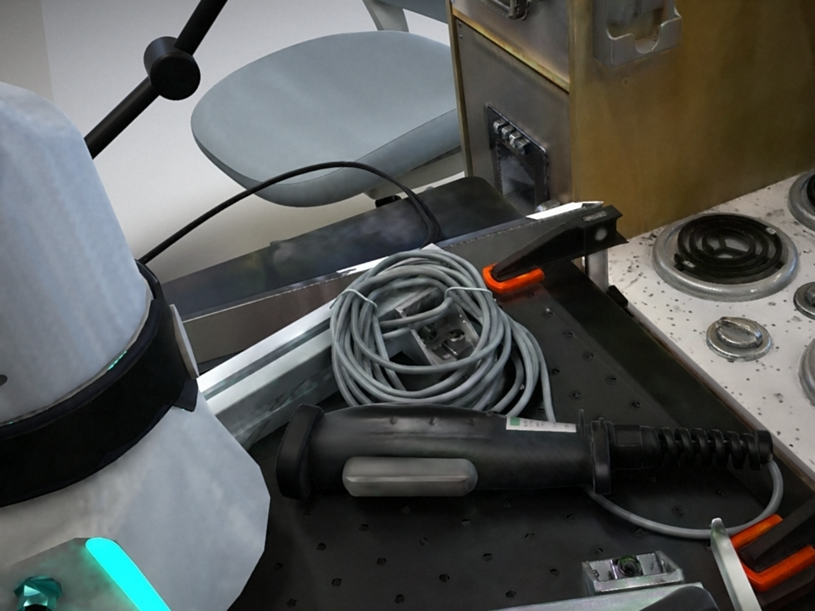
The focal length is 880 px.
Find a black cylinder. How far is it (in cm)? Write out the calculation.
Position in the image: (559, 453)
Opposite edges: (277, 452), (772, 445)
Size in pixels = √((772 − 277)² + (452 − 445)²) = 495 px
Actual size ≈ 25.9 cm
Depth = focal length × actual size ÷ size in pixels = 880 × 25.9 ÷ 495 = 46.0 cm
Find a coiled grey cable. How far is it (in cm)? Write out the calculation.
Position in the image: (361, 333)
Opposite edges: (329, 324), (527, 336)
Size in pixels = √((527 − 329)² + (336 − 324)²) = 198 px
Actual size ≈ 12.6 cm
Depth = focal length × actual size ÷ size in pixels = 880 × 12.6 ÷ 198 = 56.0 cm
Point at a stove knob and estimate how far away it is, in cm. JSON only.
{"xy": [727, 328], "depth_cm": 75.9}
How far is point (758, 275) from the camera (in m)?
0.807
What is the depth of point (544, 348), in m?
0.572
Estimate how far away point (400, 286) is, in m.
0.572
